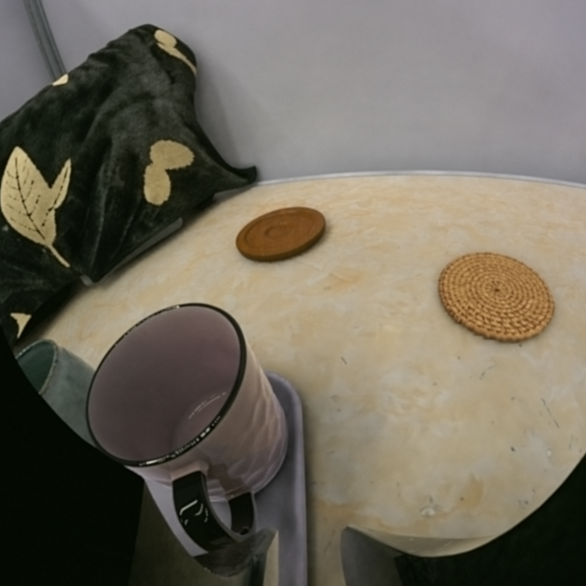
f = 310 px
> If I wanted my jaws lined up with the purple cup located at (217, 403), how far would I slide sideways? (in centimetres) Round it. Return JSON. Positive means right.
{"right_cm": -6}
> The distance from the gripper fingertips to the brown coaster located at (267, 237) is what? (in centimetres) Round it. Return JSON.
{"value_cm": 31}
> Relative move from jaws to point (70, 387)? (in centimetres) Round it. Return JSON. Positive means right and up and forward.
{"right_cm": -15, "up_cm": 1, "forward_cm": 8}
> How far does point (198, 436) sit from the gripper fingertips? (in centimetres) Round it. Return JSON.
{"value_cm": 5}
> Along the direction of approach, how far does the dark blanket located at (34, 225) lie ahead of the tips? (in centimetres) Round it. Return JSON.
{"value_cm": 23}
> How much more forward travel do the fingers need to be level with the purple cup located at (217, 403)? (in centimetres) Round it. Return JSON.
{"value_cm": 12}
